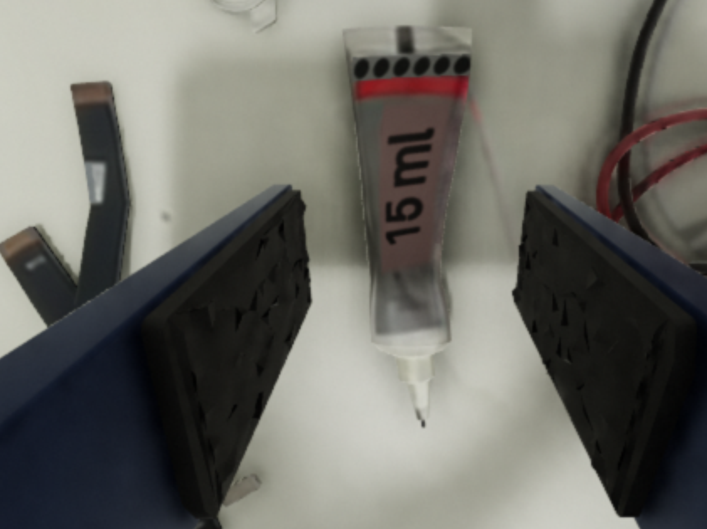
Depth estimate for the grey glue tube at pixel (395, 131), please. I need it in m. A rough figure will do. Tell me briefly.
Looks like 0.10 metres.

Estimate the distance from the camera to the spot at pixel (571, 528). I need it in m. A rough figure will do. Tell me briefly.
Estimated at 0.11 metres.

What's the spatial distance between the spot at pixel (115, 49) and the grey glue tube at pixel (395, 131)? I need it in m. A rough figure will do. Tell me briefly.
Estimated: 0.08 metres.

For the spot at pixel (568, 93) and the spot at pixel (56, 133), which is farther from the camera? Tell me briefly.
It would be the spot at pixel (56, 133).

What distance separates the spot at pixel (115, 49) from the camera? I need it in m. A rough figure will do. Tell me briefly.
About 0.12 metres.

